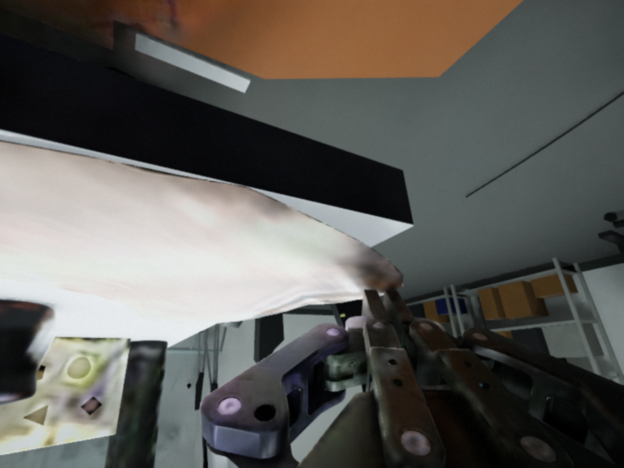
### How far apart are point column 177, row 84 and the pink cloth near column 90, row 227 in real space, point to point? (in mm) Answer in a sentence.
Between point column 177, row 84 and the pink cloth near column 90, row 227, the distance is 868 millimeters.

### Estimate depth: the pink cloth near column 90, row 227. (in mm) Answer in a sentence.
Along the camera's viewing axis, the pink cloth near column 90, row 227 is 110 millimeters out.

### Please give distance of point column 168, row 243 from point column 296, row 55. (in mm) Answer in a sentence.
Measured in 3D, the distance from point column 168, row 243 to point column 296, row 55 is 769 millimeters.

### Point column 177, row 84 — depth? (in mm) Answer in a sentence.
Point column 177, row 84 appears at a camera distance of 827 millimeters.

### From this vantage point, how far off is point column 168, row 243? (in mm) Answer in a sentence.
Relative to the camera, point column 168, row 243 sits at a depth of 126 millimeters.

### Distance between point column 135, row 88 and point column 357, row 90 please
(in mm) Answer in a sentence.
The Euclidean distance from point column 135, row 88 to point column 357, row 90 measures 883 millimeters.

